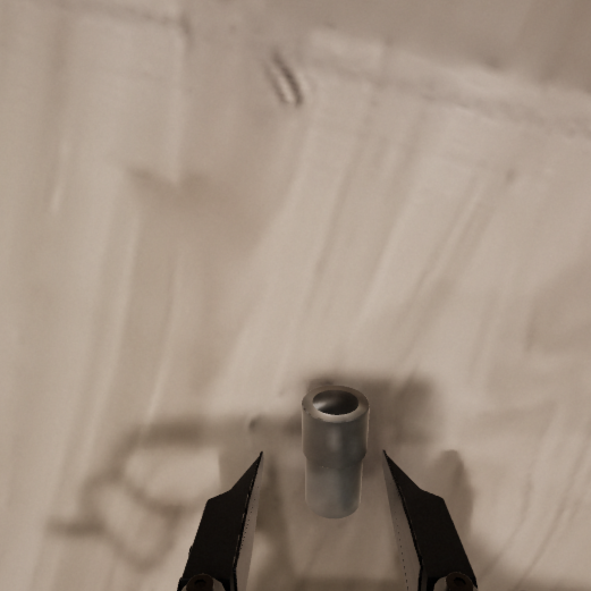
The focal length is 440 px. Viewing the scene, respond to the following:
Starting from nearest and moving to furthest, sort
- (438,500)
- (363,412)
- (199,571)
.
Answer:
(199,571) → (438,500) → (363,412)

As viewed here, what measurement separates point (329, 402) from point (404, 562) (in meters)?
0.056

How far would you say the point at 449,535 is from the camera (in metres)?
0.105

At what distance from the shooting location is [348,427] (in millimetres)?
138

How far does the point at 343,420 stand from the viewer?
0.451ft

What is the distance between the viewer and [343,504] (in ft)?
0.488

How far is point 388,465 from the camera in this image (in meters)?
0.142

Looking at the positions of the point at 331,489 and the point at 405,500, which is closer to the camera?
the point at 405,500

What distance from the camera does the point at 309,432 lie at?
143 millimetres

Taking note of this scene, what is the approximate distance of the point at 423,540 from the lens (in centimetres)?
10.4

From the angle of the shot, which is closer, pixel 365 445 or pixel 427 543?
pixel 427 543

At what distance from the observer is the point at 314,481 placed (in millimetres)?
149

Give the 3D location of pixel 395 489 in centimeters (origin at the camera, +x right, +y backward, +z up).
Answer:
(3.0, -12.9, -6.1)

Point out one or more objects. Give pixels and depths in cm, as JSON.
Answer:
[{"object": "gray pipe fitting", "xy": [338, 467], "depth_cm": 14.2}]

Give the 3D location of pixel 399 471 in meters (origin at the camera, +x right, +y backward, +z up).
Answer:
(0.033, -0.136, -0.058)
